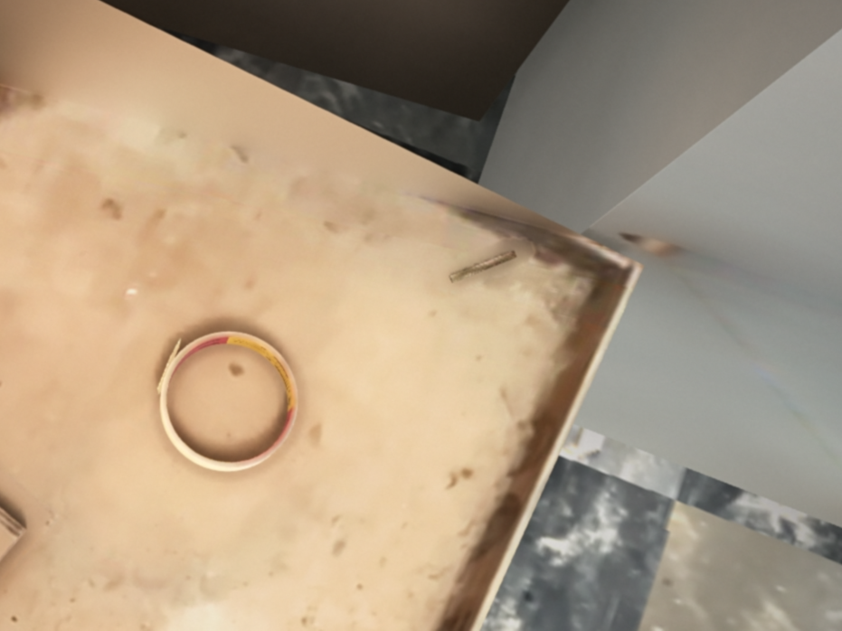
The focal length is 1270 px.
Can you estimate how wide the masking tape roll located at (269, 353) actually is? (in mm)

87 mm

What is the depth value of the masking tape roll located at (269, 353)? (in mm)

811 mm

